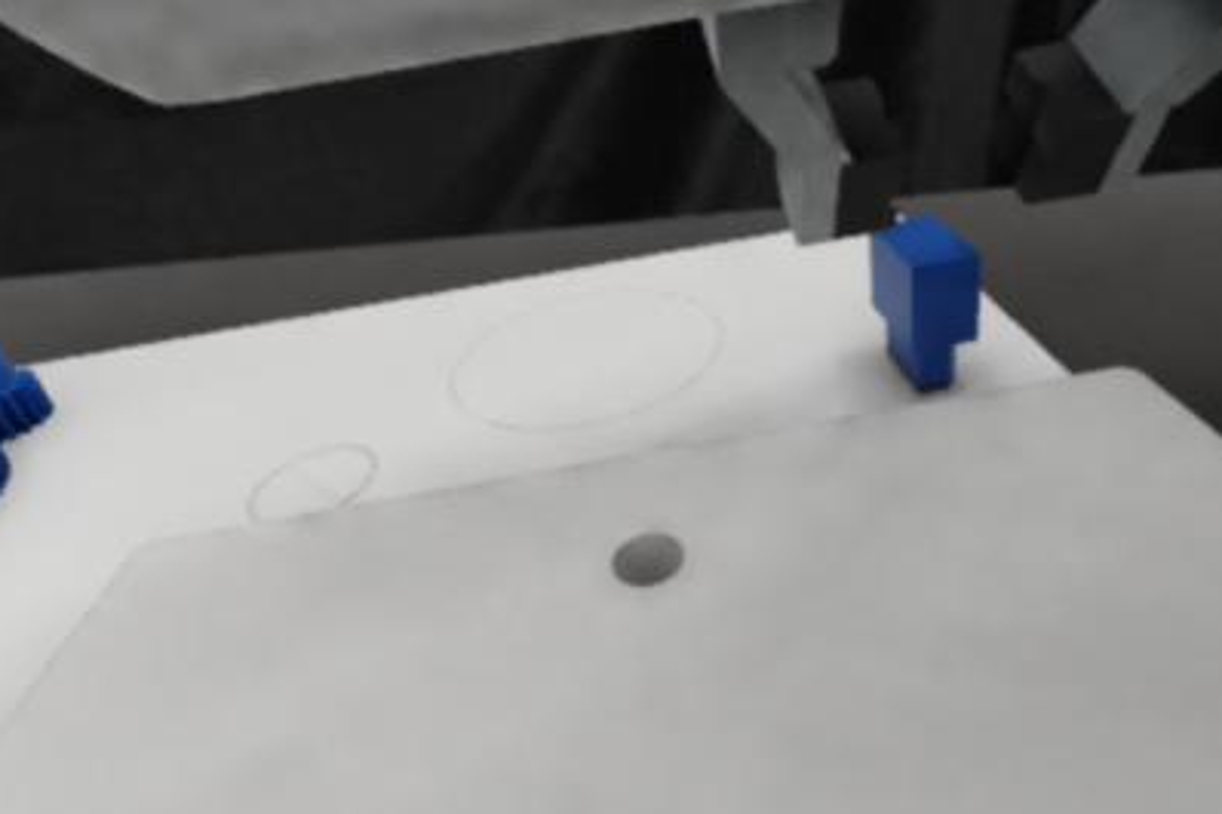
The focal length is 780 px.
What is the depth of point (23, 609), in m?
0.127
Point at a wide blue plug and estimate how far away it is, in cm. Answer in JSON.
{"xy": [919, 281], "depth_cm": 12.9}
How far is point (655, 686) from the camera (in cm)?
8.0
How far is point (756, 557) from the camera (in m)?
0.094
